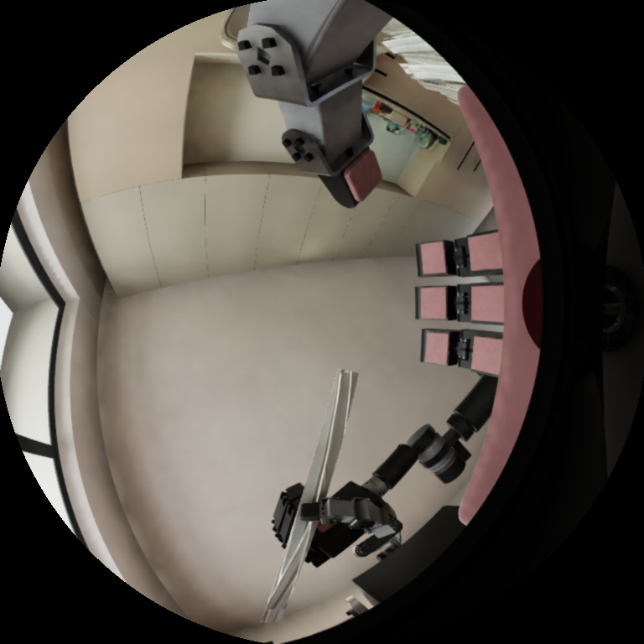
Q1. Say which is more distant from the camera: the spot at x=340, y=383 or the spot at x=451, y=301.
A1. the spot at x=340, y=383

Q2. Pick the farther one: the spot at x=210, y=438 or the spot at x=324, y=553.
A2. the spot at x=210, y=438

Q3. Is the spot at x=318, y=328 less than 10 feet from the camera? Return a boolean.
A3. true

